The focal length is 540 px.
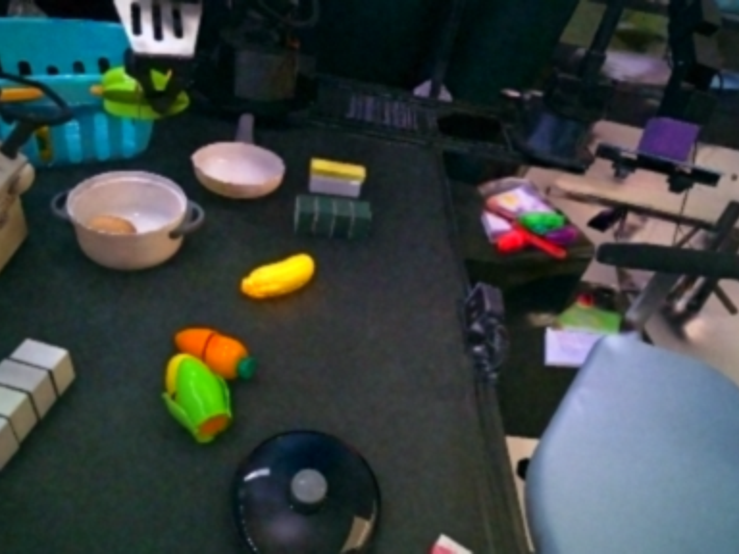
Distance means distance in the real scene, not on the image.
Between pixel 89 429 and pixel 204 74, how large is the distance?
0.644 meters

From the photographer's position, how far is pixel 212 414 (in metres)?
0.416

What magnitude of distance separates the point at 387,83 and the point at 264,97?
0.331 meters

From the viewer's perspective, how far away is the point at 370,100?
3.333 ft

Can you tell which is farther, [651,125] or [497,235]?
[497,235]

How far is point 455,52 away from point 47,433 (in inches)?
36.24

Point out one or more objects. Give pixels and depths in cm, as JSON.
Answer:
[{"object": "yellow white block", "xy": [347, 172], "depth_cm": 74.0}, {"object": "dark round lid", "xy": [291, 493], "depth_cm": 39.8}, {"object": "green block", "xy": [320, 226], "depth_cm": 66.1}]

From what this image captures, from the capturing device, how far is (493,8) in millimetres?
998

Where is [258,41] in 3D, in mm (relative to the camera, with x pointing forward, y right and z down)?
(832, -172, -366)

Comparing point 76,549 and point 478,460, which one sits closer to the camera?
point 76,549

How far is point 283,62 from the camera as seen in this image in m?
0.828

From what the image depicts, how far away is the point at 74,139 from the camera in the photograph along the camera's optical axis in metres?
0.722

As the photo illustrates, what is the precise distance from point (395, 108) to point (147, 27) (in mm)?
660

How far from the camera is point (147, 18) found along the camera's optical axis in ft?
1.334

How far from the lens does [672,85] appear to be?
0.650 m

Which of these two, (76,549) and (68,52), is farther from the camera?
(68,52)

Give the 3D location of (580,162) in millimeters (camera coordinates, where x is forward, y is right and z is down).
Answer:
(927, 360, -195)

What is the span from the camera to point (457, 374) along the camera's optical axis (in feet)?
1.799
